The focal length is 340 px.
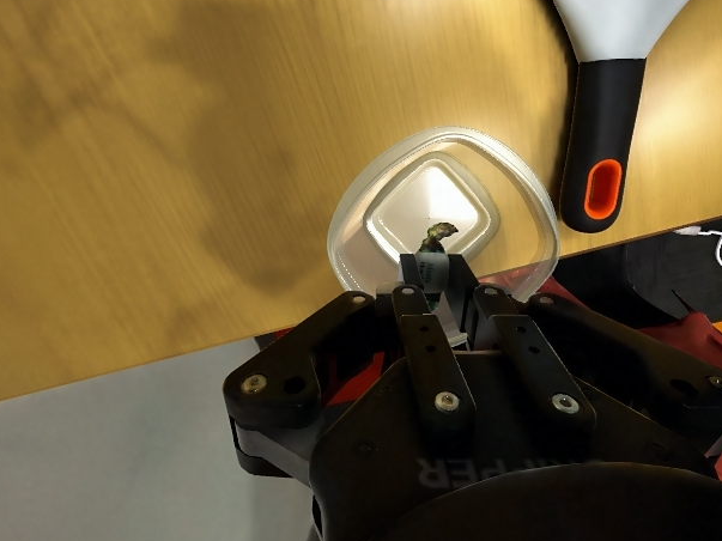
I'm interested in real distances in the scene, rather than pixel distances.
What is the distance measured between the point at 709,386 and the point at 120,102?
1.079 ft

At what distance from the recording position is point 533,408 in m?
0.08

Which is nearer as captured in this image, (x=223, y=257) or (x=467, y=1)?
(x=467, y=1)

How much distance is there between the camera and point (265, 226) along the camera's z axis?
267 millimetres

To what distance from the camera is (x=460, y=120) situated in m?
0.23

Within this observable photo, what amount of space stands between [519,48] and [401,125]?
0.09 metres

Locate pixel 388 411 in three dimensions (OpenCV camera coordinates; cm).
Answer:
(0.7, 3.2, 8.0)

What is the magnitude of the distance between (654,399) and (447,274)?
3.55 inches

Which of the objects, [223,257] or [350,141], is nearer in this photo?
[350,141]

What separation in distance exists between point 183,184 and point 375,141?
146 mm

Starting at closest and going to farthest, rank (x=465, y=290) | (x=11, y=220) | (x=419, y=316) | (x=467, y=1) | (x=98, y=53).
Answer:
(x=419, y=316) → (x=465, y=290) → (x=467, y=1) → (x=98, y=53) → (x=11, y=220)

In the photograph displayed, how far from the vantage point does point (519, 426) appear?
0.247 ft

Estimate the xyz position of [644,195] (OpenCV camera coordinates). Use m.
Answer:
(0.206, -0.055, 0.236)

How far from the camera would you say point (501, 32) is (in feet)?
0.67

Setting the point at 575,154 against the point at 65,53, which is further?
the point at 65,53

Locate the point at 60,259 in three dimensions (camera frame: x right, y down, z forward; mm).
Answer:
(-245, -10, 291)

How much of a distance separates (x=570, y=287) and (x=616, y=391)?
520 millimetres

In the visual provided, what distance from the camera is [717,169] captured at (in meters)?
0.23

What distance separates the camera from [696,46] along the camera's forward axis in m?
0.20

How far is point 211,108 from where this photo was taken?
0.23m

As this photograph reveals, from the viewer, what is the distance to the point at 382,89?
22.2 cm

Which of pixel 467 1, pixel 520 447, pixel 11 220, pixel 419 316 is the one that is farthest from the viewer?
pixel 11 220

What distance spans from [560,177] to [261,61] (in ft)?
0.72
